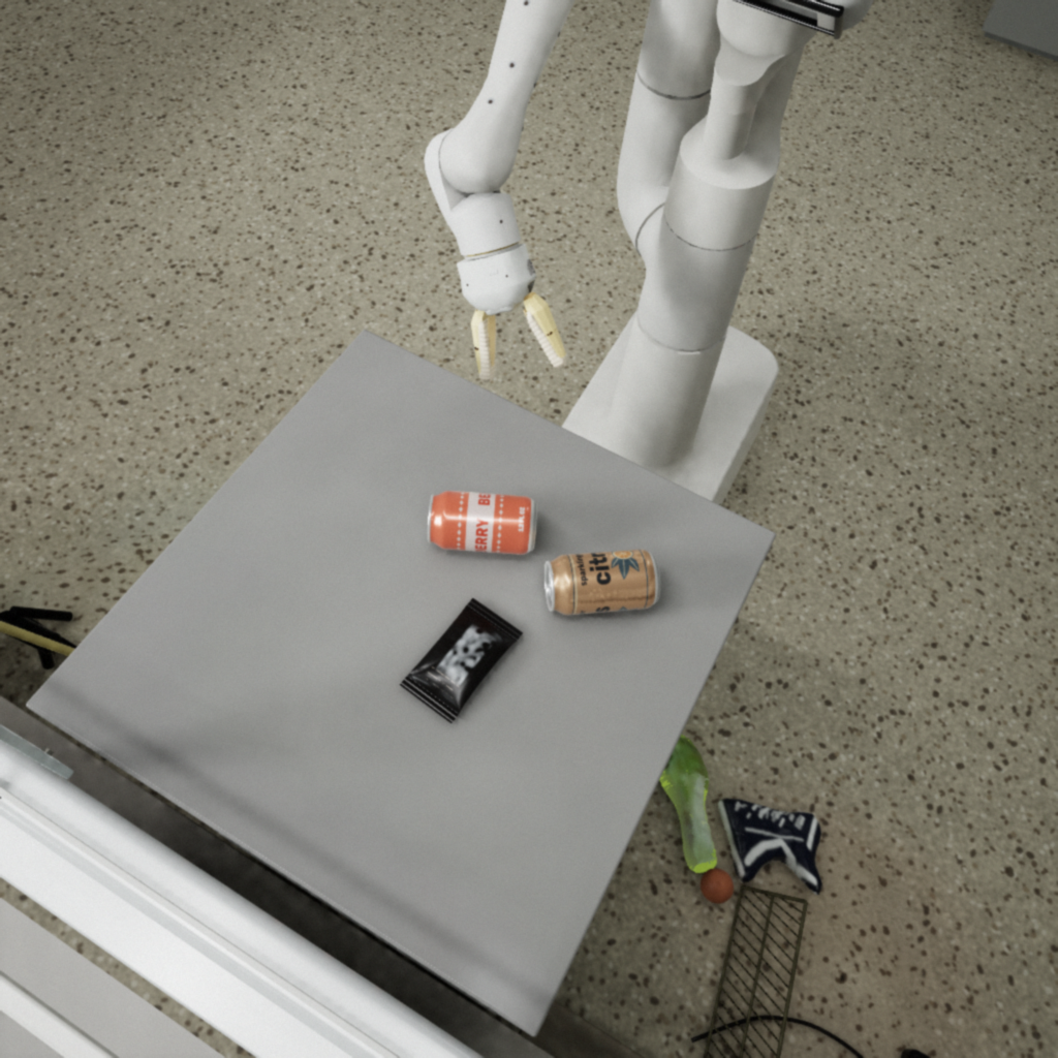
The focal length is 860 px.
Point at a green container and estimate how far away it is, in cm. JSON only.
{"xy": [699, 852], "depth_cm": 162.1}
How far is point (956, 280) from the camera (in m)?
2.49
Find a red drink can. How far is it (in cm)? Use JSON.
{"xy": [494, 531], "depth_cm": 92.4}
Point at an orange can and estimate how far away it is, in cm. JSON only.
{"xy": [598, 582], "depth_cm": 89.7}
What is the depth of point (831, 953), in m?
1.60
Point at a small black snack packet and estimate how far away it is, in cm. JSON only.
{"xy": [463, 639], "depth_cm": 90.1}
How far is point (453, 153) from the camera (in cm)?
101.2
